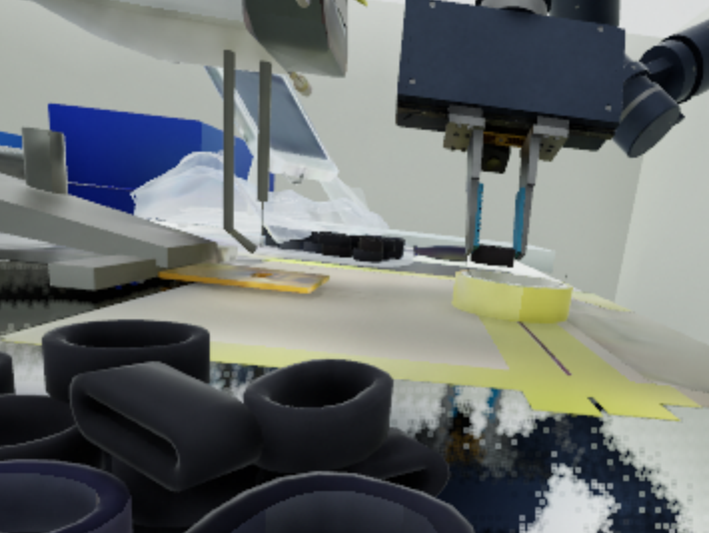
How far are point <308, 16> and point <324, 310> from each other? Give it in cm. 16.0cm or so.
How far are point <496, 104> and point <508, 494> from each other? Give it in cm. 31.2cm or so.
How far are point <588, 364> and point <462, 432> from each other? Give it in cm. 11.9cm or so.
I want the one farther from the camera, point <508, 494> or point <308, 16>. That would be point <308, 16>.
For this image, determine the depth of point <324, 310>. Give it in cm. Roughly 31.8cm.
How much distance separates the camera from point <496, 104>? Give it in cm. Around 36.6cm.
